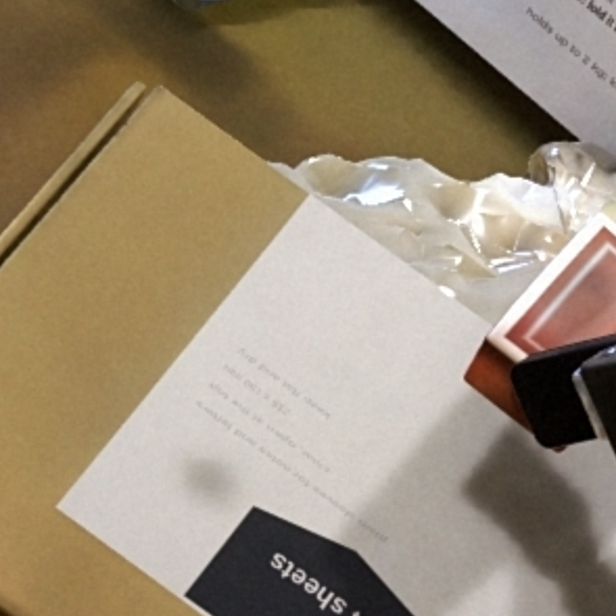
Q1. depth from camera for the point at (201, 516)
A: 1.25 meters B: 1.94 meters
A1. A

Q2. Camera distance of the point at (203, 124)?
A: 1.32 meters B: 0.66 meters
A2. A

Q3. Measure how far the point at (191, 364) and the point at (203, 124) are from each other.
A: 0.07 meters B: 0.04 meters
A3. A

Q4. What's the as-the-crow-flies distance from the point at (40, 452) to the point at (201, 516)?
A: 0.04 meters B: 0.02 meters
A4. A

